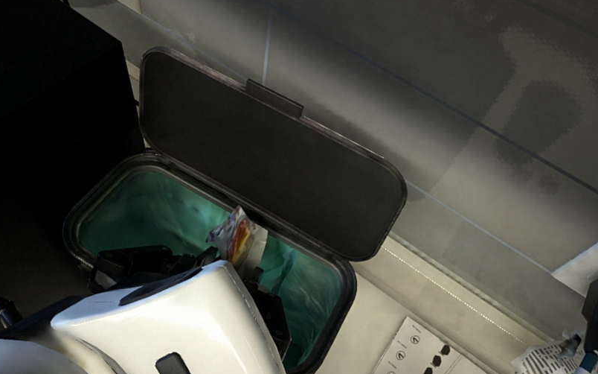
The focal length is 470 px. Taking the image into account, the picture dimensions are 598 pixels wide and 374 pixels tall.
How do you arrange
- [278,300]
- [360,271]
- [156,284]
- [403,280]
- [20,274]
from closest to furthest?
[156,284] < [278,300] < [20,274] < [403,280] < [360,271]

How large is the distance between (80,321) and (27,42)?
0.823ft

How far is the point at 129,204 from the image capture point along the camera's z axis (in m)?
0.459

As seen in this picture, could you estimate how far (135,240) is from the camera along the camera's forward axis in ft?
1.670

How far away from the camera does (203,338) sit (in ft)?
0.557

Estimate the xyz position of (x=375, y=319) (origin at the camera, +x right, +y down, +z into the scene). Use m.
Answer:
(0.097, 0.169, 0.597)

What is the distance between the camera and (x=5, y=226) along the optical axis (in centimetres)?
35.4

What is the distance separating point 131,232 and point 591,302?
42.8 centimetres

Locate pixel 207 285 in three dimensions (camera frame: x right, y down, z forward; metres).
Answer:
(-0.034, 0.036, 0.171)

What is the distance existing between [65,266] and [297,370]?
0.257 meters

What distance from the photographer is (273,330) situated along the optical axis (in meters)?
0.287

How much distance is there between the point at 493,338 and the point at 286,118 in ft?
1.231

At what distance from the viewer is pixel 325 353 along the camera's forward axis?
354 mm

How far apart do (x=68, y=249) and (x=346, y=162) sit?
0.762ft

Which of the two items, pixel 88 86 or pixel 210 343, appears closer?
pixel 210 343

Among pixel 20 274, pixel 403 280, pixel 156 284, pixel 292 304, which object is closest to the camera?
pixel 156 284

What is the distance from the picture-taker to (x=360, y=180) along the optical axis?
343 millimetres

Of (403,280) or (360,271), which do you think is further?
(360,271)

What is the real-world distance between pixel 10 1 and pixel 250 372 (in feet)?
1.124

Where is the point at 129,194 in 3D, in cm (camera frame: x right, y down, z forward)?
(-16.5, 0.7, 45.1)

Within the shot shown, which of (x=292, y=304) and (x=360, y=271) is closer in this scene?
(x=292, y=304)

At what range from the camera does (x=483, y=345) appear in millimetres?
559

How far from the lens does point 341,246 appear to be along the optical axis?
39.1 centimetres
